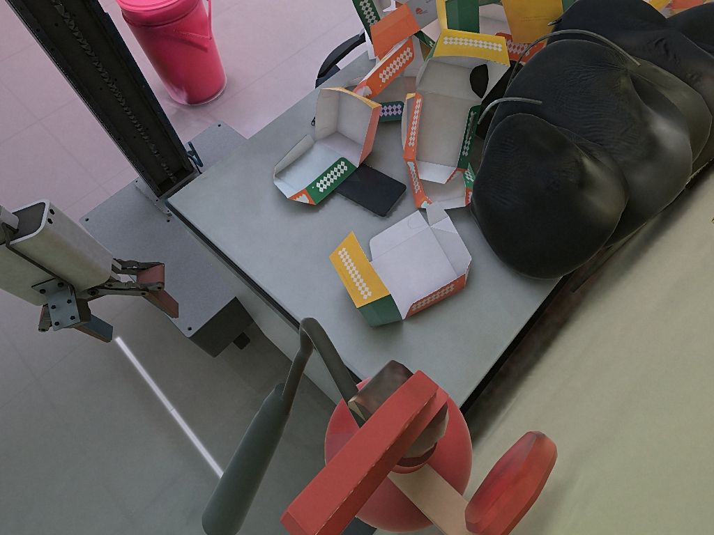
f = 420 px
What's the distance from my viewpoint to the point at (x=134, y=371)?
approximately 1449mm
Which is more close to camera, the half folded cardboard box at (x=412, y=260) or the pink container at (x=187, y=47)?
the half folded cardboard box
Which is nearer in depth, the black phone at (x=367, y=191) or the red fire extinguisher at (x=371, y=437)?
the red fire extinguisher
